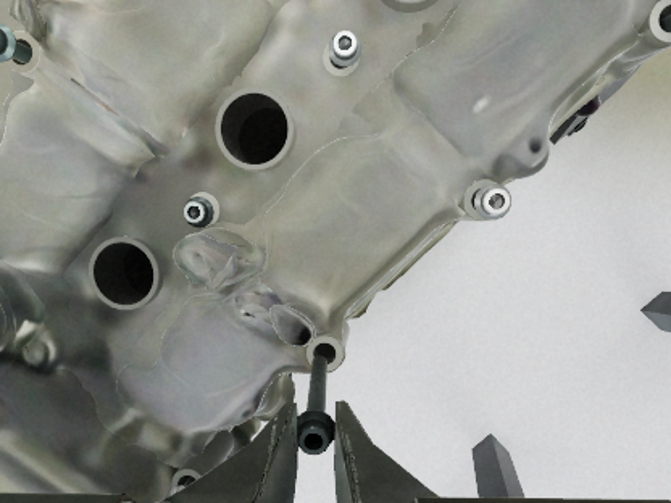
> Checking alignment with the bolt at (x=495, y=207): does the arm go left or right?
That's right.
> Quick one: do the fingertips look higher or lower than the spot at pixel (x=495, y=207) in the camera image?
The fingertips are lower in the camera image.
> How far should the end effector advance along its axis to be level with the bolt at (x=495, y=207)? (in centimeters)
Approx. 6.3 centimeters.
